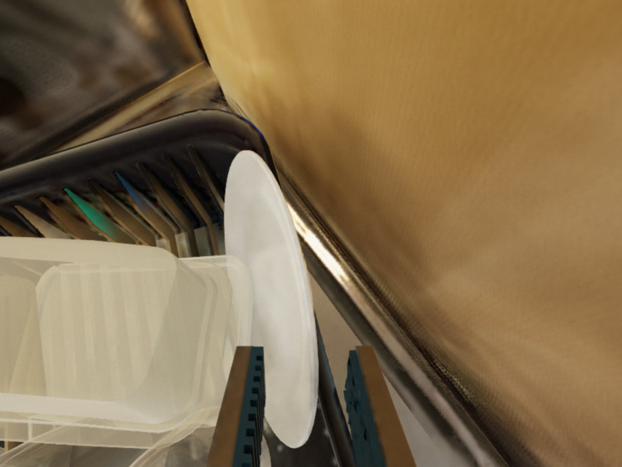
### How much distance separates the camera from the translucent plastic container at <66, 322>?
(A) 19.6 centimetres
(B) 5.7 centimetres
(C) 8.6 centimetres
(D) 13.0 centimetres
D

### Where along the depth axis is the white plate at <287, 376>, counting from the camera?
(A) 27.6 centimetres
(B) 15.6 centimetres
B

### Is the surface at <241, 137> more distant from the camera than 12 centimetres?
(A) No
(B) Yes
B

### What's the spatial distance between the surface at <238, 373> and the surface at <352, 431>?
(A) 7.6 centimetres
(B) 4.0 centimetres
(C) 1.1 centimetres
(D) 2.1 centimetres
B

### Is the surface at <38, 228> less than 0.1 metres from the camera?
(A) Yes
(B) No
B

